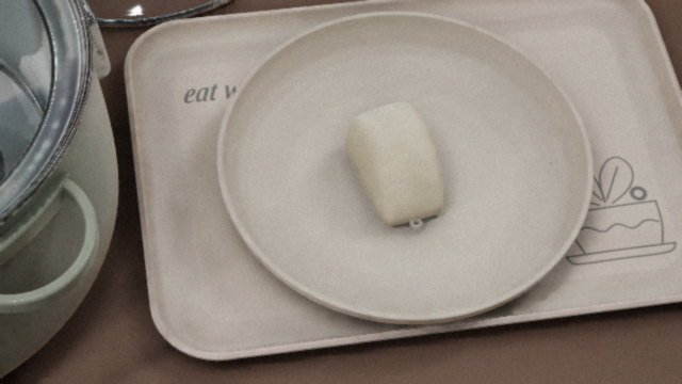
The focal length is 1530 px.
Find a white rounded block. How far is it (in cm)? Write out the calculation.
Pixel: (406, 188)
Edge pixels: (372, 109), (423, 218)
Span in pixels = √((423 - 372)² + (218 - 109)²) = 120 px
Physical span ≈ 6.3 cm
Depth = focal length · physical span / span in pixels = 1530 · 6.3 / 120 = 80.3 cm
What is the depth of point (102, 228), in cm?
75.1
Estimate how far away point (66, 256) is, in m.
0.72
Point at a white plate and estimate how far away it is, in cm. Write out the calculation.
Pixel: (287, 157)
Edge pixels: (217, 168), (593, 168)
Span in pixels = 593 - 217 = 376 px
Physical span ≈ 19.9 cm
Depth = focal length · physical span / span in pixels = 1530 · 19.9 / 376 = 81.0 cm
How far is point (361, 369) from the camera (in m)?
0.77
